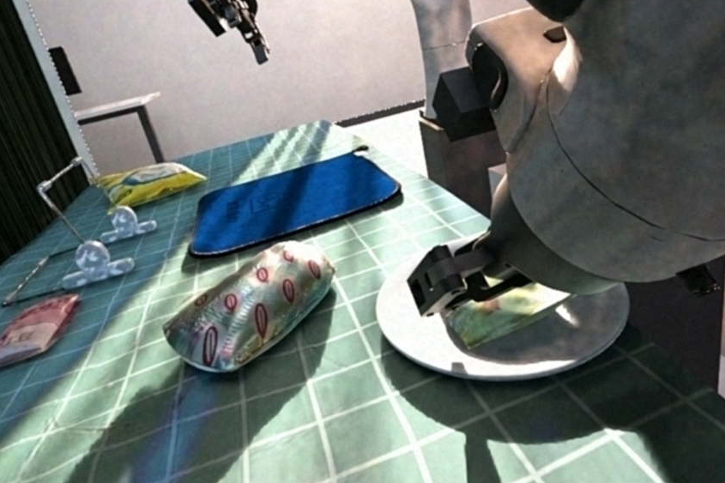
Please tell me how long the silver packet seen at (232, 304) is. [centimetres] Roughly is fine.
15
Now find how far the stand seen at (89, 251) is from the blue towel seen at (329, 188). [centimetres] Roughly is fine.
33
Tell me which of the pink packet seen at (33, 325) and the silver packet seen at (232, 304) sits nearer to the lens.
silver packet
